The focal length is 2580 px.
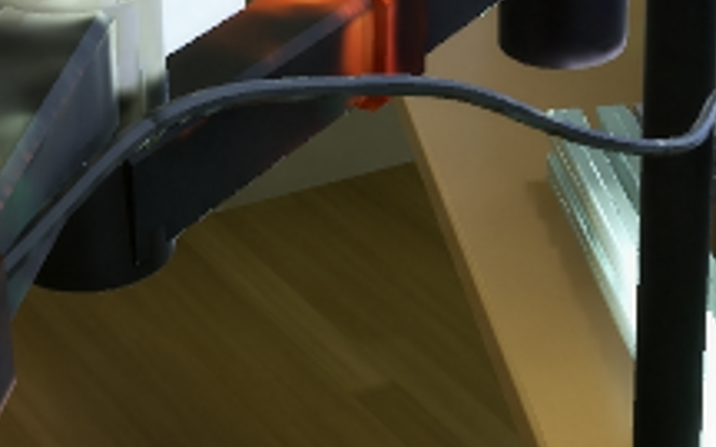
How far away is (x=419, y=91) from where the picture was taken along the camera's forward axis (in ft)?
1.657

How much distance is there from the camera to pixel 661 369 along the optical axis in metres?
0.917

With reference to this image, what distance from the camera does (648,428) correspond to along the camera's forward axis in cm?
93.2

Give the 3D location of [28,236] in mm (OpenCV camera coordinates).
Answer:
(-48, 2, 375)

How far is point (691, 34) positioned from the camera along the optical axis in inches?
33.74

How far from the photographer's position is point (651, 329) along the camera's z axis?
2.994 feet

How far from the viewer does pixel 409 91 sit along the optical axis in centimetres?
50.2

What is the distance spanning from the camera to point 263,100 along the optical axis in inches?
18.09

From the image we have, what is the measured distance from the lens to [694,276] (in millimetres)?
901

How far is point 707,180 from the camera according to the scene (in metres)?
0.887
